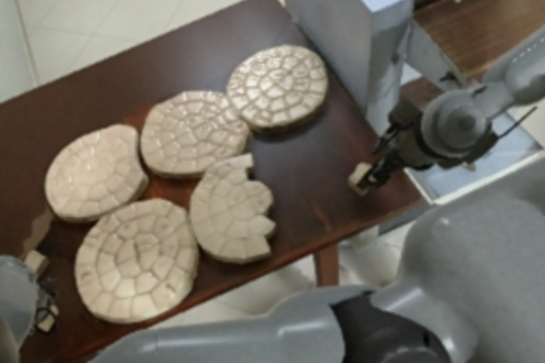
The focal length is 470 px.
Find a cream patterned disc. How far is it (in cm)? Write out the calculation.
Pixel: (137, 240)
Edges: (77, 282), (196, 242)
Size in pixels = √((196 − 77)² + (282 − 242)²) = 126 px
True size ≈ 27.0 cm
Depth = focal length × true size ÷ size in pixels = 470 × 27.0 ÷ 126 = 100.7 cm
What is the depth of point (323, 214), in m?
1.02
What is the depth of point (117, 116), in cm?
126.5
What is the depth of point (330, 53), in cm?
121.5
